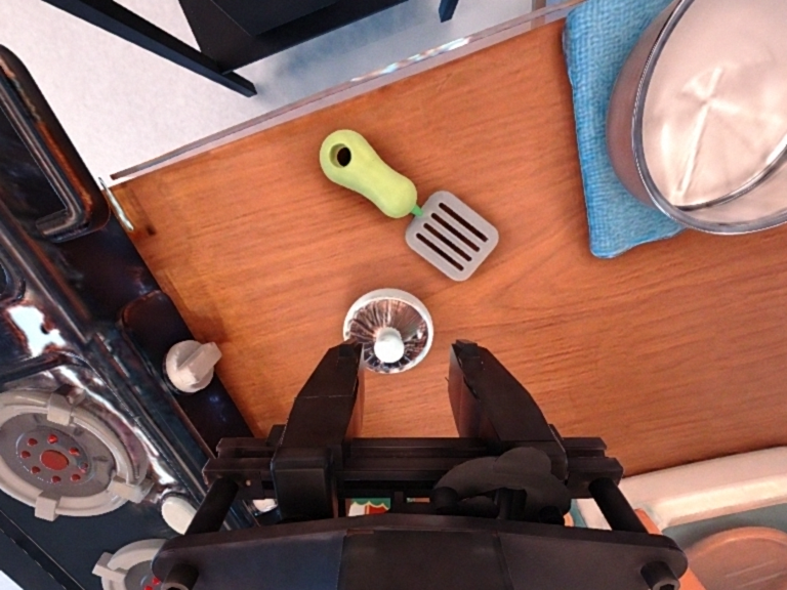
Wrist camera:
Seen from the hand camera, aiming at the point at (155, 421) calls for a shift down.
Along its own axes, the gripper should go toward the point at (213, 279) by 102 mm to the left and 13 mm up.
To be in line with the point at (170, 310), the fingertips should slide 123 mm to the left.
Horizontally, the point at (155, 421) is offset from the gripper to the left.
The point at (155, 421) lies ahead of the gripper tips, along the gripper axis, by 20 mm.
